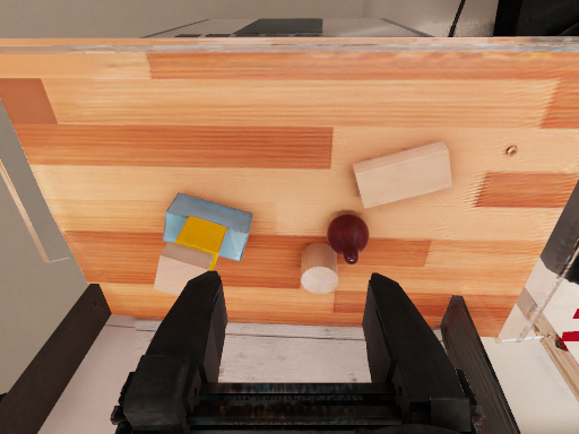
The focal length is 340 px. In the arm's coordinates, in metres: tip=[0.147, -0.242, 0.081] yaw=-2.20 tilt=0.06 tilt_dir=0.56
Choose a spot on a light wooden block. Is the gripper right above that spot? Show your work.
Light wooden block: pixel (372, 182)
Going straight down, the gripper lands at: (302, 156)
Gap right in the picture ≈ 0.049 m
Gap up in the picture ≈ -0.011 m
Picture right, in the arm's axes = (cos(yaw), sin(yaw)) = (cos(-2.20), sin(-2.20)) = (-0.589, -0.808)
Picture up, in the arm's axes = (-sin(yaw), cos(yaw)) = (0.808, -0.589)
Move = gap right · picture right + gap up · picture up = 0.049 · (-0.589, -0.808) + (-0.011) · (0.808, -0.589) = (-0.038, -0.033) m
New position = tip + move = (0.147, -0.242) + (-0.038, -0.033) = (0.109, -0.275) m
Distance to move = √((-0.038)² + (-0.033)²) = 0.050 m
Lined up (within 0.02 m)? 0.050 ≥ 0.02, so no
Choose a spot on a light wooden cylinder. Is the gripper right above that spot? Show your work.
Light wooden cylinder: pixel (326, 277)
Going straight down, the gripper lands at: (302, 156)
Gap right in the picture ≈ 0.021 m
Gap up in the picture ≈ -0.086 m
Picture right, in the arm's axes = (cos(yaw), sin(yaw)) = (cos(-2.20), sin(-2.20)) = (-0.589, -0.808)
Picture up, in the arm's axes = (-sin(yaw), cos(yaw)) = (0.808, -0.589)
Move = gap right · picture right + gap up · picture up = 0.021 · (-0.589, -0.808) + (-0.086) · (0.808, -0.589) = (-0.082, 0.034) m
New position = tip + move = (0.147, -0.242) + (-0.082, 0.034) = (0.065, -0.208) m
Distance to move = √((-0.082)² + 0.034²) = 0.089 m
Lined up (within 0.02 m)? 0.089 ≥ 0.02, so no
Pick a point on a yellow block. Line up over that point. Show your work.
Yellow block: pixel (201, 236)
Going straight down, the gripper lands at: (302, 156)
Gap right in the picture ≈ -0.064 m
Gap up in the picture ≈ -0.038 m
Picture right, in the arm's axes = (cos(yaw), sin(yaw)) = (cos(-2.20), sin(-2.20)) = (-0.589, -0.808)
Picture up, in the arm's axes = (-sin(yaw), cos(yaw)) = (0.808, -0.589)
Move = gap right · picture right + gap up · picture up = -0.064 · (-0.589, -0.808) + (-0.038) · (0.808, -0.589) = (0.007, 0.074) m
New position = tip + move = (0.147, -0.242) + (0.007, 0.074) = (0.154, -0.168) m
Distance to move = √(0.007² + 0.074²) = 0.074 m
Lined up before moving (within 0.02 m)? 0.074 ≥ 0.02, so no
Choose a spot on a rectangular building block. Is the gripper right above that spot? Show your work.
Rectangular building block: pixel (230, 243)
Going straight down, the gripper lands at: (302, 156)
Gap right in the picture ≈ -0.051 m
Gap up in the picture ≈ -0.058 m
Picture right, in the arm's axes = (cos(yaw), sin(yaw)) = (cos(-2.20), sin(-2.20)) = (-0.589, -0.808)
Picture up, in the arm's axes = (-sin(yaw), cos(yaw)) = (0.808, -0.589)
Move = gap right · picture right + gap up · picture up = -0.051 · (-0.589, -0.808) + (-0.058) · (0.808, -0.589) = (-0.017, 0.075) m
New position = tip + move = (0.147, -0.242) + (-0.017, 0.075) = (0.130, -0.167) m
Distance to move = √((-0.017)² + 0.075²) = 0.077 m
Lined up (within 0.02 m)? 0.077 ≥ 0.02, so no
